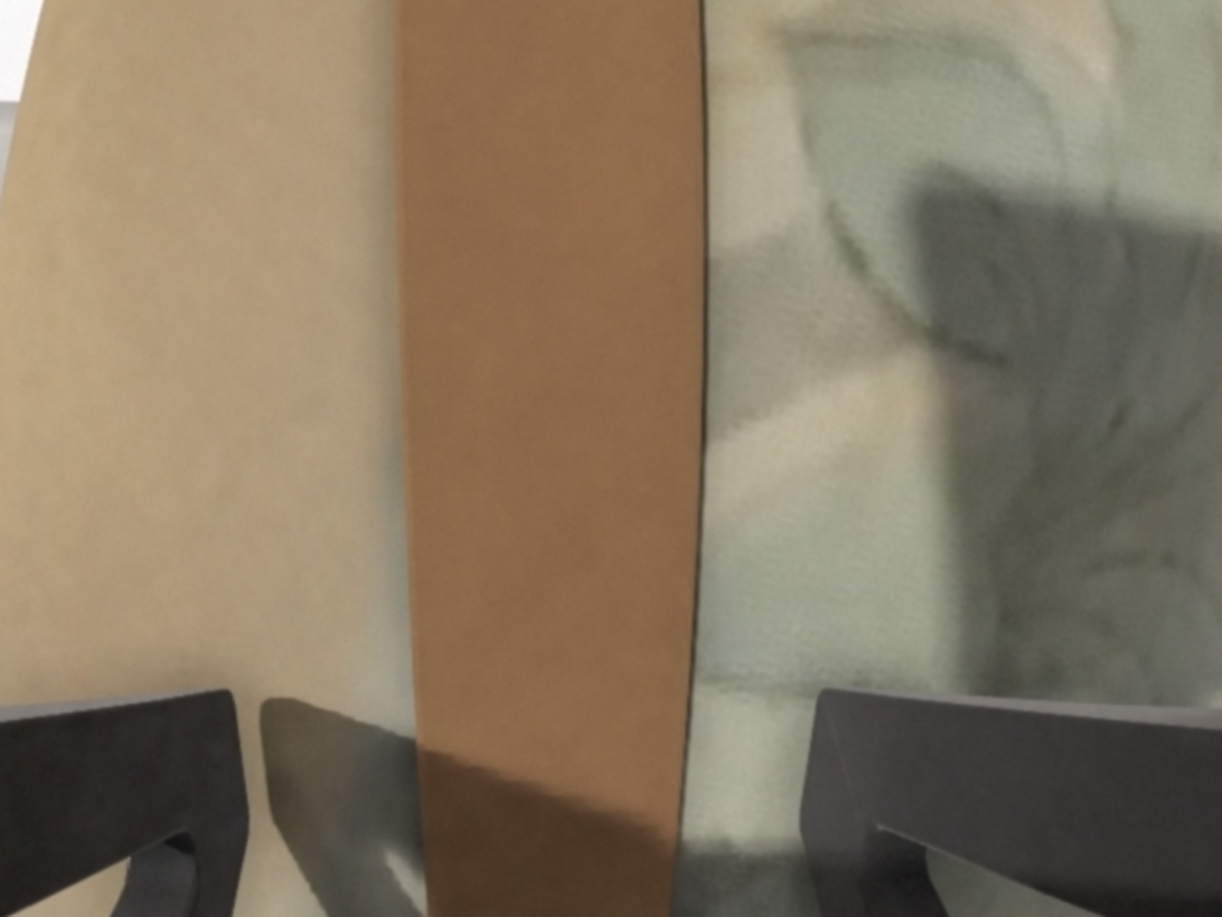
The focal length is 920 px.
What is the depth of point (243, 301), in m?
0.073
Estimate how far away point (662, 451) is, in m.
0.074
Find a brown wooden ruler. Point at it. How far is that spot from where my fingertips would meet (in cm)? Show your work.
Where the fingertips would meet: pixel (527, 762), depth ≈ 7.9 cm
Brown wooden ruler: pixel (588, 56), depth ≈ 6.5 cm
Forward = object depth − fingertip depth = 6.5 − 7.9 = -1.4 cm
Right of the fingertips ≈ 0.5 cm
Down from the fingertips ≈ -5.7 cm
Straight-line distance = √(forward² + right² + down²) = √((-1.4)² + 0.5² + (-5.7)²) = 5.9 cm
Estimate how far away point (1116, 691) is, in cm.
8.4
